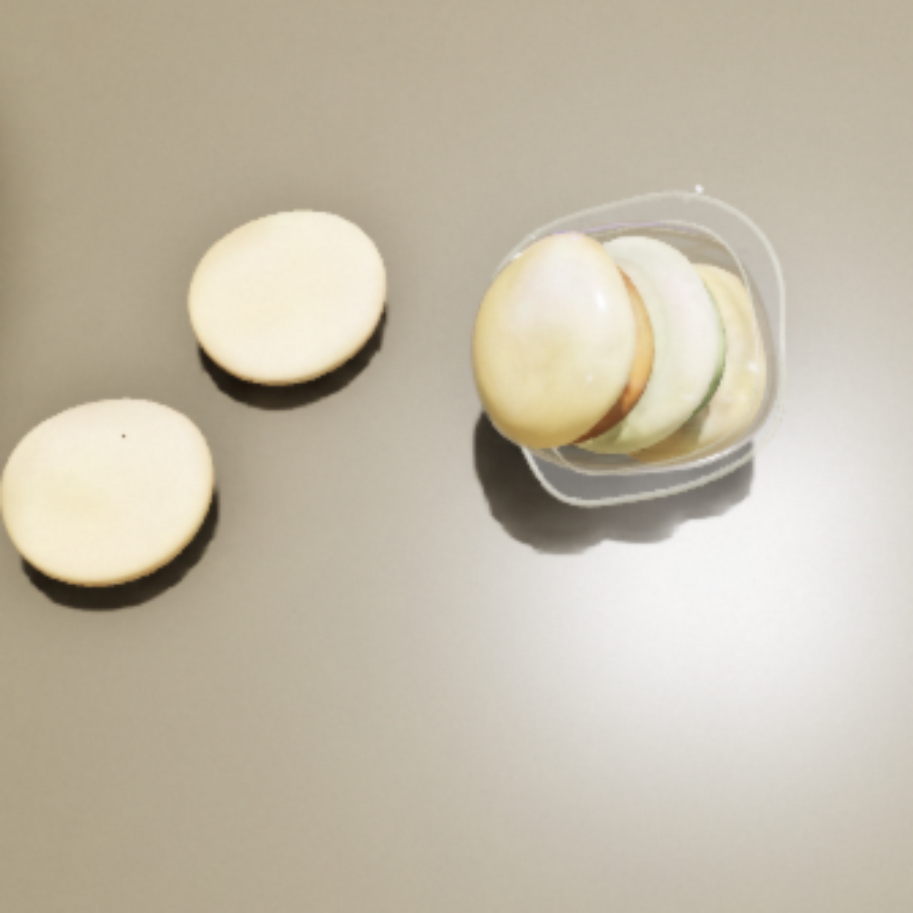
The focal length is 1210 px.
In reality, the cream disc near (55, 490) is 0.9 inches wide.
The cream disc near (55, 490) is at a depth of 5.5 inches.
